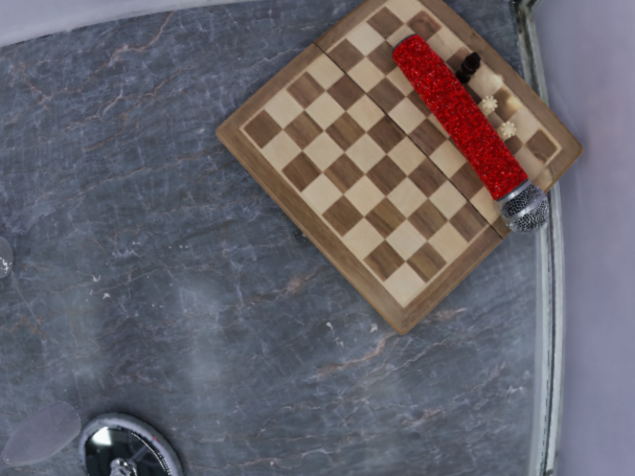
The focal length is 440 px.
closer to viewer the clear wine glass at (25,447) vs the silver wine glass rack at (106,458) = clear wine glass
real distance the red microphone at (533,206) to the silver wine glass rack at (106,458) (inches) = 22.4
depth at the red microphone at (533,206) (inches) = 14.8
the spot at pixel (375,437) range from camera (inches) = 18.4
depth reading for the spot at pixel (543,236) (inches) = 18.7
the clear wine glass at (25,447) → the spot at pixel (543,236) length (inches) = 24.6
depth at the spot at pixel (53,376) (inches) = 19.7
viewer distance to the spot at pixel (449,224) (inches) = 17.0
